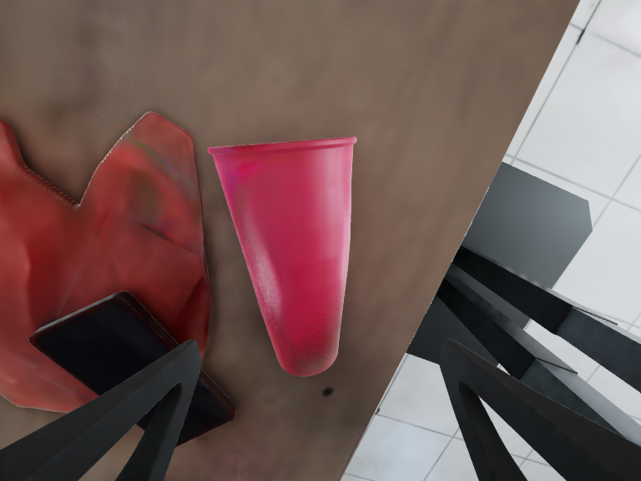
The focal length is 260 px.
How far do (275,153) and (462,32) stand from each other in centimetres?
16.8

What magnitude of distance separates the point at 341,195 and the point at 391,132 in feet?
0.285

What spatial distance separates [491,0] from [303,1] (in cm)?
12.6

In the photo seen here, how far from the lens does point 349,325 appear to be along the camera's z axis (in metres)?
0.239

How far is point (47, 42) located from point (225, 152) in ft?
0.601

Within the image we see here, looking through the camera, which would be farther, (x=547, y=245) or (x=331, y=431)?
(x=547, y=245)

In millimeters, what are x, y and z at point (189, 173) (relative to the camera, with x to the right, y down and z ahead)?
(-102, -52, 200)

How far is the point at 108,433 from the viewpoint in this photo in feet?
0.202

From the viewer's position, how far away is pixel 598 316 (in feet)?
1.217

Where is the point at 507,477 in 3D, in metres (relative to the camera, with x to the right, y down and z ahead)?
(0.055, 0.070, 0.076)

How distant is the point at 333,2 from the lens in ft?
0.566

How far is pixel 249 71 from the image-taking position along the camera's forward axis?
0.183 meters

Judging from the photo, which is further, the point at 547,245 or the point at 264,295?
the point at 547,245

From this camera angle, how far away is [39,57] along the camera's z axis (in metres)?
0.181

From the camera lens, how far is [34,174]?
0.195 m

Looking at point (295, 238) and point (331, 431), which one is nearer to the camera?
point (295, 238)

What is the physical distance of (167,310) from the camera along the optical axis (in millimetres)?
215
